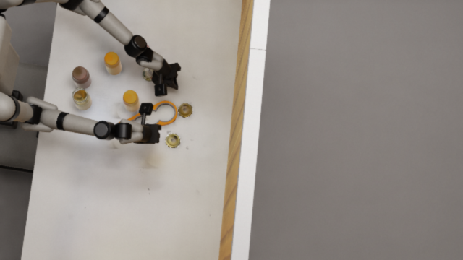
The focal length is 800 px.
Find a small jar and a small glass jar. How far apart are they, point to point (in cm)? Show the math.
Small jar: pixel (85, 81), depth ≈ 294.3 cm
Small glass jar: pixel (82, 96), depth ≈ 293.0 cm
Difference across the image ≈ 5.7 cm
Depth difference = 294.3 - 293.0 = 1.3 cm
Total distance = √(difference across the image² + depth difference²) = √(5.7² + 1.3²) = 5.8 cm
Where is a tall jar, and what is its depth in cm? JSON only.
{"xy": [113, 60], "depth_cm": 291.6}
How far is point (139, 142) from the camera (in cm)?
281.5
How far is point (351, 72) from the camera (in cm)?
388.7
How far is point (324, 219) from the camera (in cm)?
373.5
